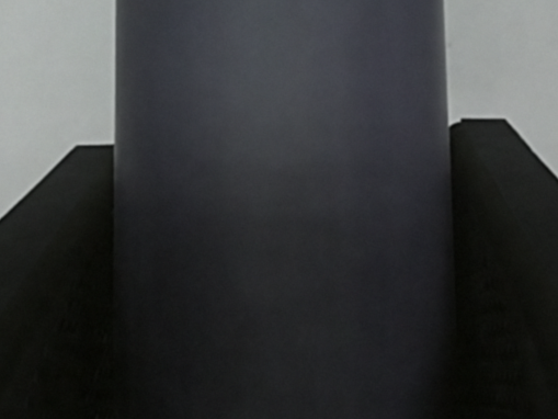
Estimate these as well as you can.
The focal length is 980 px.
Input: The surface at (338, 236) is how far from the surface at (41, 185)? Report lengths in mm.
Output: Straight line: 29 millimeters.
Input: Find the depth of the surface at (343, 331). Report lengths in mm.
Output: Roughly 72 millimeters from the viewpoint.
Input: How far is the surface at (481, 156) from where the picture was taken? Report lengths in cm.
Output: 8.1 centimeters.
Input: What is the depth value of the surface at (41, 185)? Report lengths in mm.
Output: 86 millimeters, roughly.
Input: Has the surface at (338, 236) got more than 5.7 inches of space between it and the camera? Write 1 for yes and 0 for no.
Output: 0
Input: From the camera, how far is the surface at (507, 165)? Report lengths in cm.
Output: About 7.9 centimeters.
